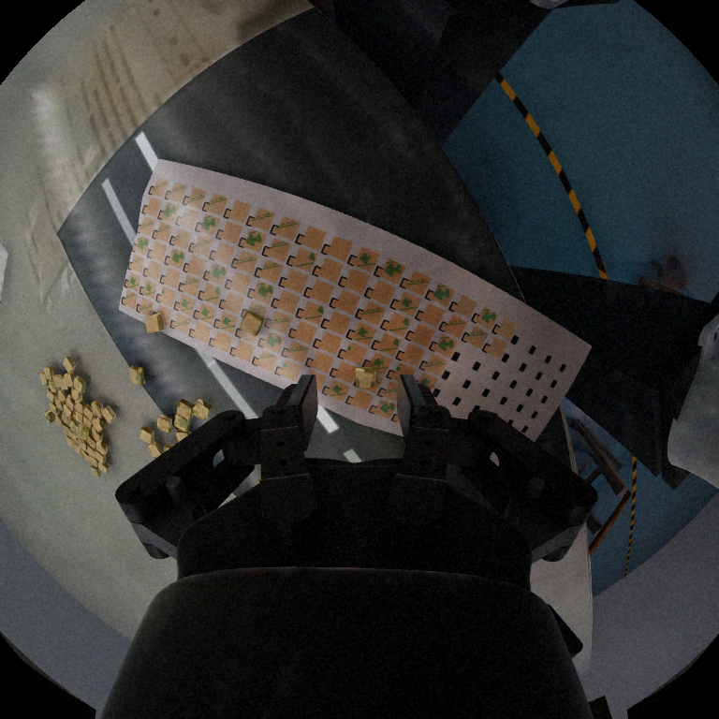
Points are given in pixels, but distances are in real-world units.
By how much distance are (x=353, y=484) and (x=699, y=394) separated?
293mm

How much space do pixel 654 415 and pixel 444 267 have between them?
0.251 meters

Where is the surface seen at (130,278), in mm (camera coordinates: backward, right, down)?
(-154, -144, -51)

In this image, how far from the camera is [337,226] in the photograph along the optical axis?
147 millimetres

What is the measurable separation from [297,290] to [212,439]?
0.091 m

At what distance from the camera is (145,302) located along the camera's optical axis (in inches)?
6.29

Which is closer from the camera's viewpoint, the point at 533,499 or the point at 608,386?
the point at 533,499

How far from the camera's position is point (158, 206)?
5.54 inches

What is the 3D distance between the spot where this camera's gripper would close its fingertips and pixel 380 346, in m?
0.031

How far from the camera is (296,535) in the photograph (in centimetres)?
5.5

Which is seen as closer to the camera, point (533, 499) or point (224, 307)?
point (533, 499)

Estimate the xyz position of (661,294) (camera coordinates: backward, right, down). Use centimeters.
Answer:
(-23.8, 35.6, -7.7)

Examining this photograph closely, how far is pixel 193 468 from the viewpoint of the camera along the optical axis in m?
0.082

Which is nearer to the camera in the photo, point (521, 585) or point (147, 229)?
point (521, 585)

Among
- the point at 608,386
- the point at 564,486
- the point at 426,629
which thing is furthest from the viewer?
the point at 608,386

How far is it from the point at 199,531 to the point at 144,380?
165 millimetres

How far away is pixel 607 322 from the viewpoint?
28.7 cm

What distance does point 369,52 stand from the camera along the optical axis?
0.702 ft

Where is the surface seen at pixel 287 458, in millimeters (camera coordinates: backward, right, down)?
(-78, -19, 26)

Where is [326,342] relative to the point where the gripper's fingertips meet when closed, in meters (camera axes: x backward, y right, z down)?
(-0.012, -0.017, -0.028)

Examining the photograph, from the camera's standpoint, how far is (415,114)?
13.0 cm

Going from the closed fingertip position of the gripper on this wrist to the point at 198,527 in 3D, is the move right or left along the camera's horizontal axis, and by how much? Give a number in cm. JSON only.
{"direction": "left", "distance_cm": 3.6}

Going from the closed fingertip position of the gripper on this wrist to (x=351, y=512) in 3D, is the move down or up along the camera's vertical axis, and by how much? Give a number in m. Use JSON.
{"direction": "down", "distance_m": 0.018}

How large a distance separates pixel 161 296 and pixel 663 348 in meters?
0.411

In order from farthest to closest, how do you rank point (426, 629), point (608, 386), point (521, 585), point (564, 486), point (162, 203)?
point (608, 386), point (162, 203), point (564, 486), point (521, 585), point (426, 629)

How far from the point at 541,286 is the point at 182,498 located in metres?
0.576

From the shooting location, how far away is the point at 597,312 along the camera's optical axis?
1.028ft
